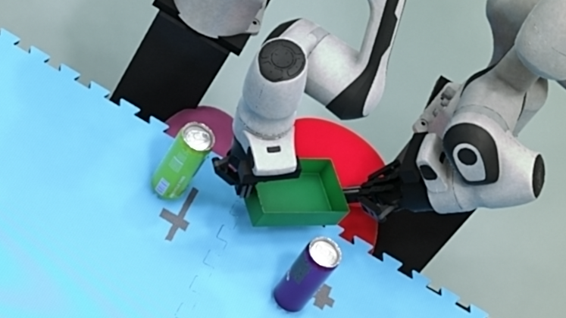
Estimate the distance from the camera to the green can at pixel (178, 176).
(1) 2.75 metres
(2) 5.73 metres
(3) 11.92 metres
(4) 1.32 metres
(1) 2.75 metres
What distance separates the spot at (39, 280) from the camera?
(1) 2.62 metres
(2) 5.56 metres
(1) 2.62 metres
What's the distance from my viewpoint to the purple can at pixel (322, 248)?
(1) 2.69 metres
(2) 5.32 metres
(1) 2.69 metres
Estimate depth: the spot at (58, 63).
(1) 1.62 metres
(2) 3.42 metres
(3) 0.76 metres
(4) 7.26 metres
(2) 3.42 metres
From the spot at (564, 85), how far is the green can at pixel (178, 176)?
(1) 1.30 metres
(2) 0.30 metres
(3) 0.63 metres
(3) 0.63 metres
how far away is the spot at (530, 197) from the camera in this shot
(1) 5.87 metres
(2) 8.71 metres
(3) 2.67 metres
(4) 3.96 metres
(3) 2.67 metres
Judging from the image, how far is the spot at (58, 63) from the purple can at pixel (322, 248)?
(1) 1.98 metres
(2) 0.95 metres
(2) 0.95 metres
